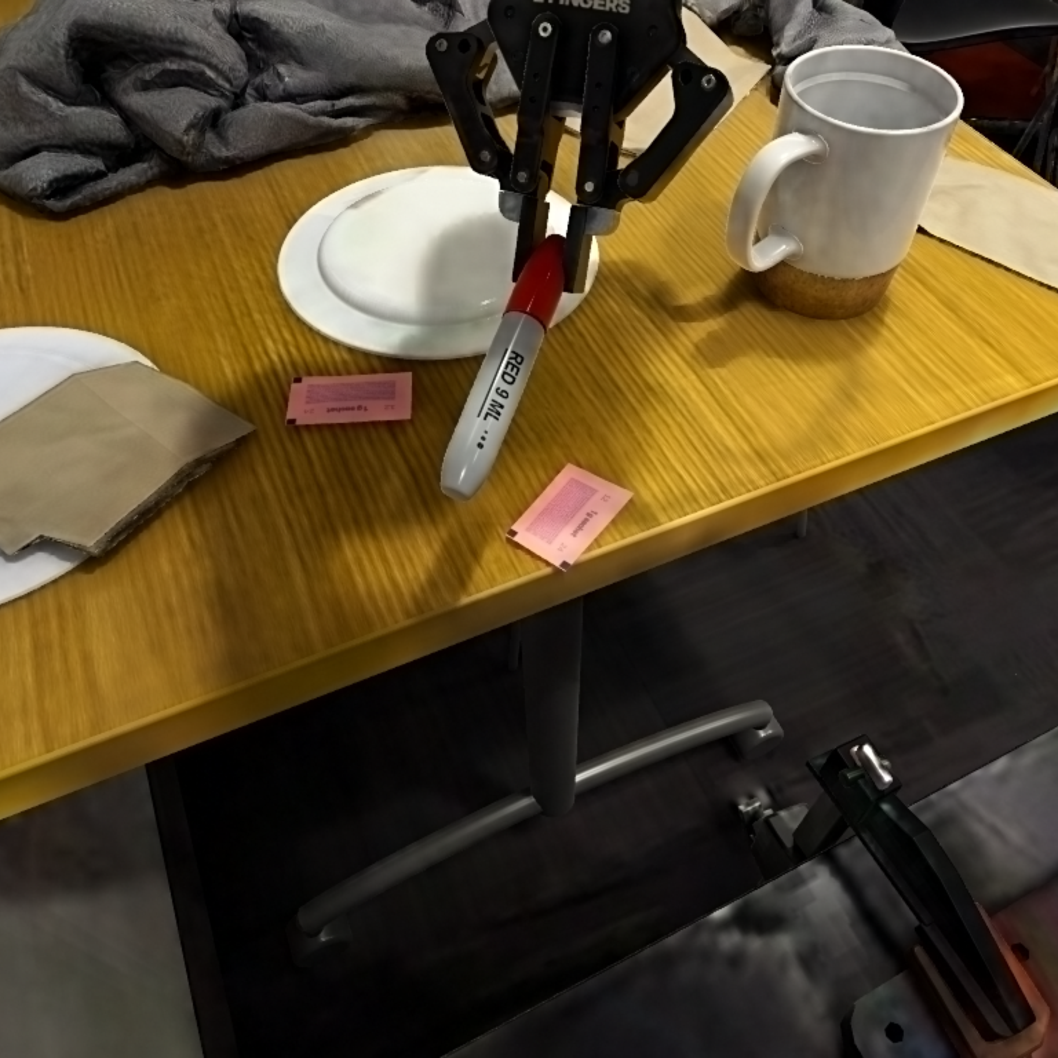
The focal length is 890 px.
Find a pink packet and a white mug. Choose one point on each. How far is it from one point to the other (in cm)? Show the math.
Pink packet: pixel (362, 391), depth ≈ 45.8 cm
White mug: pixel (853, 207), depth ≈ 44.5 cm
Difference across the image ≈ 26.4 cm
Depth difference = 45.8 − 44.5 = 1.3 cm
Straight-line distance = √(difference across the image² + depth difference²) = √(26.4² + 1.3²) = 26.4 cm
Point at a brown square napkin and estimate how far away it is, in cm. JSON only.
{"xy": [43, 481], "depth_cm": 40.2}
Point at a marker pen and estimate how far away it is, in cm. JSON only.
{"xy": [473, 433], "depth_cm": 35.1}
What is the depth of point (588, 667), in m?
1.261
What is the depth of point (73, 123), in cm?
54.5
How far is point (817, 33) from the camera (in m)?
0.654
